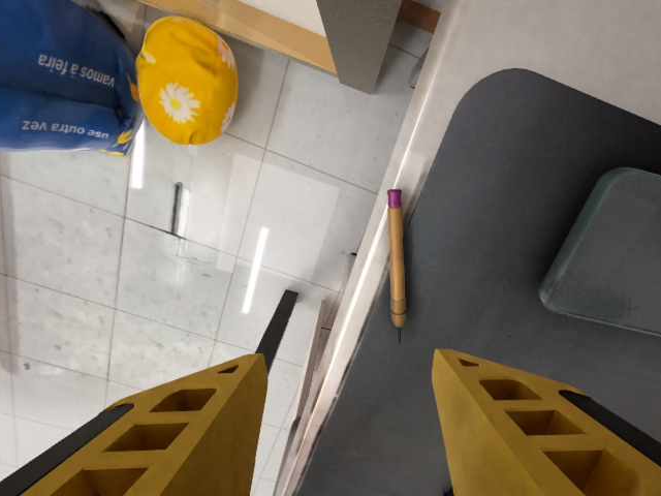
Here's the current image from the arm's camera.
<question>Distance between the spot at (x=98, y=334) and the yellow floral cloth at (x=176, y=75) please
Answer in a sentence.</question>
<answer>The 3D distance between the spot at (x=98, y=334) and the yellow floral cloth at (x=176, y=75) comes to 88.8 cm.</answer>
<question>Distance between the spot at (x=32, y=128) and the spot at (x=83, y=131) please
Answer in a sentence.</question>
<answer>The 3D distance between the spot at (x=32, y=128) and the spot at (x=83, y=131) comes to 8.9 cm.</answer>
<question>Distance between the spot at (x=476, y=260) and the spot at (x=136, y=375) please
Answer in a sentence.</question>
<answer>The 3D distance between the spot at (x=476, y=260) and the spot at (x=136, y=375) comes to 125.9 cm.</answer>
<question>Distance between the spot at (x=656, y=378) and the spot at (x=587, y=17) please
Answer in a sentence.</question>
<answer>The 3D distance between the spot at (x=656, y=378) and the spot at (x=587, y=17) comes to 23.0 cm.</answer>
<question>Range to the spot at (x=587, y=17)? Answer in a sentence.</question>
<answer>The estimated depth of the spot at (x=587, y=17) from the camera is 11.4 cm.</answer>
